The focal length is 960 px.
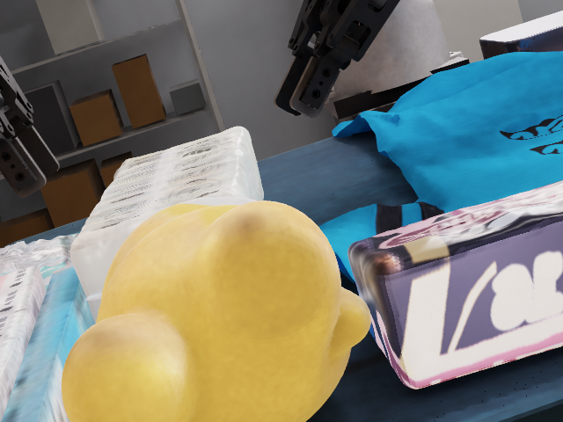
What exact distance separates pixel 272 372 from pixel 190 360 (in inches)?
1.21

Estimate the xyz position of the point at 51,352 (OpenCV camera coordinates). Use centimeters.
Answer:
(-10.9, 6.8, 45.7)

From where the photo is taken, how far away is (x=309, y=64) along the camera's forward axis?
0.656m

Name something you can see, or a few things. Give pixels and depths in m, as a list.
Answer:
- yellow plush toy (247, 319): 0.344 m

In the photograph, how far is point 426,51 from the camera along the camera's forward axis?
1161 millimetres

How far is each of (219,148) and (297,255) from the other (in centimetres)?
40.0

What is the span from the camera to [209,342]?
352mm

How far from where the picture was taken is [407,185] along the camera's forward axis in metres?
0.740

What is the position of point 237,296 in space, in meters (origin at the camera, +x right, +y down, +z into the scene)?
(-0.015, 0.031, 0.343)

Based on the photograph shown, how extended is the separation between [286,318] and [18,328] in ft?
0.688

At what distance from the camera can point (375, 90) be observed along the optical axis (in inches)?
45.38

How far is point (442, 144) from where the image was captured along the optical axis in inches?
31.17

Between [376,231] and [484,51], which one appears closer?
[376,231]

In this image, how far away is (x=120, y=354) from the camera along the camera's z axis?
1.096ft

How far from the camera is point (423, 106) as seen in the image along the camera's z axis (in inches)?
37.56

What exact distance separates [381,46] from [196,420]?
0.845 meters

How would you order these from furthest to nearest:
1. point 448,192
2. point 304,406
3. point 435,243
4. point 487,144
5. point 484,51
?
1. point 484,51
2. point 487,144
3. point 448,192
4. point 435,243
5. point 304,406

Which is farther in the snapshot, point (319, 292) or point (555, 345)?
point (555, 345)
